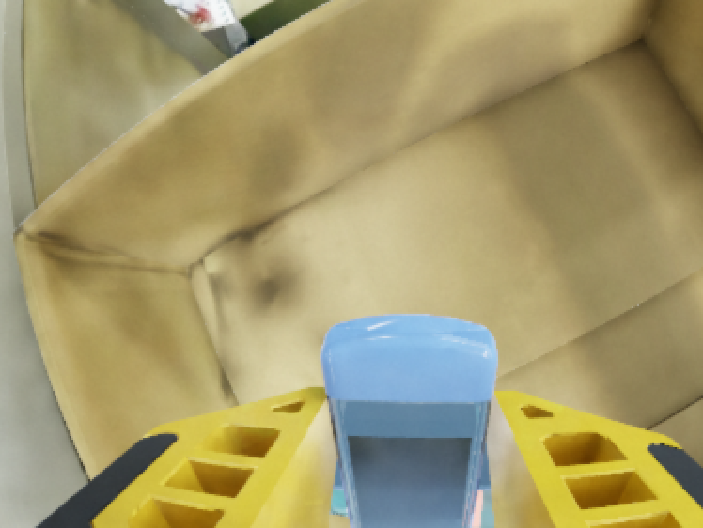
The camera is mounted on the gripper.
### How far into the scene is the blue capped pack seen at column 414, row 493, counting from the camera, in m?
0.099

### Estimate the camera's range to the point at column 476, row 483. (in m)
0.096

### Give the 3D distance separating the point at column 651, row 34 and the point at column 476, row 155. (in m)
0.137

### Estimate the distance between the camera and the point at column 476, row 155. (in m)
0.267

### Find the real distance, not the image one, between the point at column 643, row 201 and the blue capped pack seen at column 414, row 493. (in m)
0.223

